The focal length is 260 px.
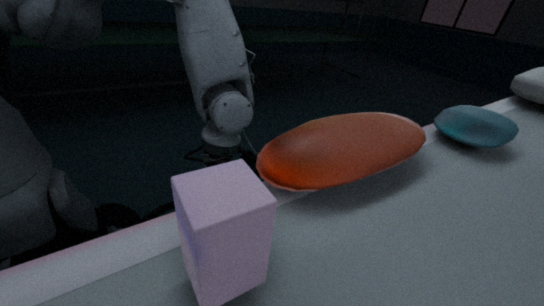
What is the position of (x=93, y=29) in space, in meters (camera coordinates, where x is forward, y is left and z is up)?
(0.463, 0.324, 0.224)

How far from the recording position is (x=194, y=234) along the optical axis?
0.184 ft

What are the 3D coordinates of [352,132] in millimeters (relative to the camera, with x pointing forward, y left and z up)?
(153, -48, 13)

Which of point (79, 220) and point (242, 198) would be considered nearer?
point (242, 198)

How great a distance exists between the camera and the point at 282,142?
15.2 cm

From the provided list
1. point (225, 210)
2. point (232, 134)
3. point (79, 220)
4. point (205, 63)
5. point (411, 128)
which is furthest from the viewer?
point (79, 220)

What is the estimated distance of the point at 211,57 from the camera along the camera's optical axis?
1.338 feet

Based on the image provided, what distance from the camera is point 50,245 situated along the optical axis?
0.914m

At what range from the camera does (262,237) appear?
71 mm

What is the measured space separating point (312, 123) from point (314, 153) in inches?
1.28

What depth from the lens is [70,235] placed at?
93.3cm

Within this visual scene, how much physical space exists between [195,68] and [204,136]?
0.142 m

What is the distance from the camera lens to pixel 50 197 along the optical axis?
638 millimetres

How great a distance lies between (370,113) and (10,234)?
0.780 meters

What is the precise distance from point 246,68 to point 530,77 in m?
0.377

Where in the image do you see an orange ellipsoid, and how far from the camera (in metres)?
[316, 165], 0.131 metres

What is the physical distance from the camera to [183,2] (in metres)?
0.368

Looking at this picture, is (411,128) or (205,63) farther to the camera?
(205,63)
